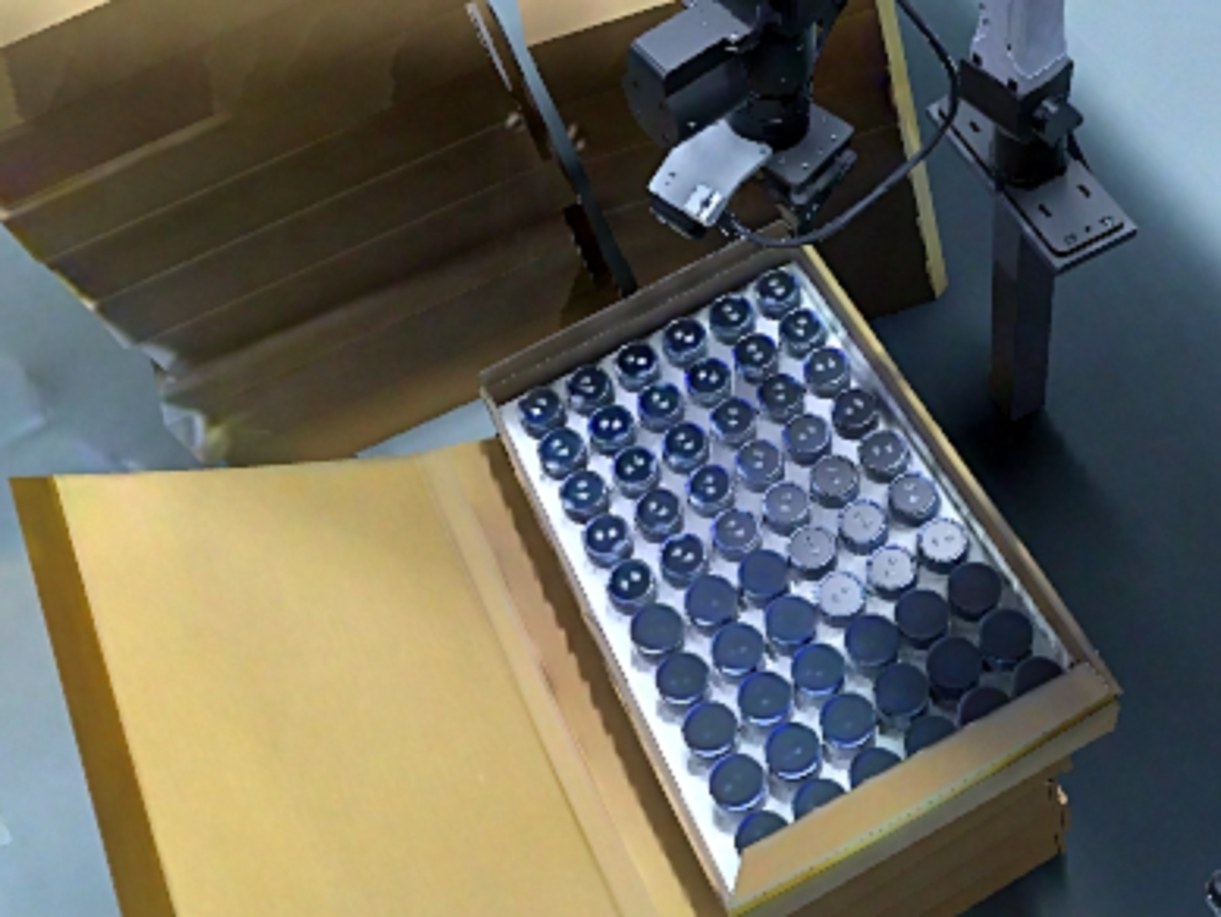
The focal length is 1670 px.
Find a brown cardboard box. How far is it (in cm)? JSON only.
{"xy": [1037, 761], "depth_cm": 117.9}
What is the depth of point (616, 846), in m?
1.185
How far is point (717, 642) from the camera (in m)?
1.222
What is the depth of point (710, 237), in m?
1.694
